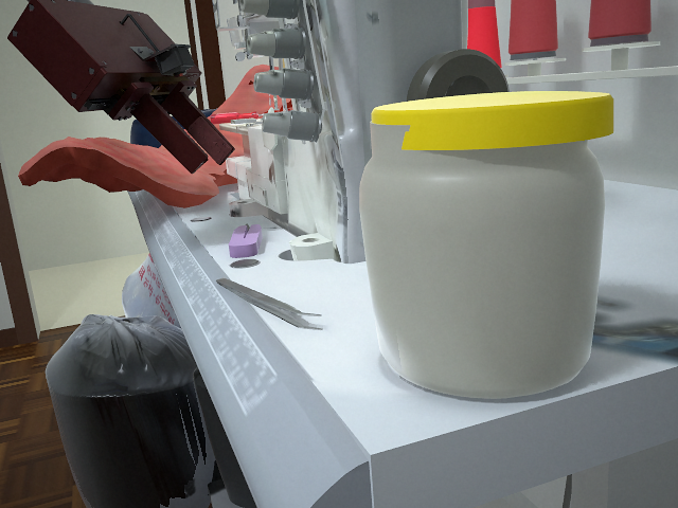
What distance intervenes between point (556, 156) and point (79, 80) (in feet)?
1.29

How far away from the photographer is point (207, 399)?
3.837 ft

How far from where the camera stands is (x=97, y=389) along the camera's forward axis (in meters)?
1.19

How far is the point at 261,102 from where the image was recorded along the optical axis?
3.516 ft

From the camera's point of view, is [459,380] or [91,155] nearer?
[459,380]

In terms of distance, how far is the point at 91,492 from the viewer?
128.4 cm

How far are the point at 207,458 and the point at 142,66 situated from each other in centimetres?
98.4

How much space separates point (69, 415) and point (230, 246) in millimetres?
839

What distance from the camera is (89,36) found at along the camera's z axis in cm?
51.2

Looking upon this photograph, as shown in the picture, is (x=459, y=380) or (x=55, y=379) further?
(x=55, y=379)

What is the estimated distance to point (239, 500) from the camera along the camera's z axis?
4.109ft

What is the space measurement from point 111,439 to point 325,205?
2.917ft

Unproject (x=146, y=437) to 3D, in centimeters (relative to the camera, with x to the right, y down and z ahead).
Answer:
(-37.3, 35.7, 122.5)

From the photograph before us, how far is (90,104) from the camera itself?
0.50 metres

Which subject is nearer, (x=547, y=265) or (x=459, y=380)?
(x=547, y=265)

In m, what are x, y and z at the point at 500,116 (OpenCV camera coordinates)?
(0.062, -0.052, 0.241)

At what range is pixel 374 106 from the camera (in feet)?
1.52
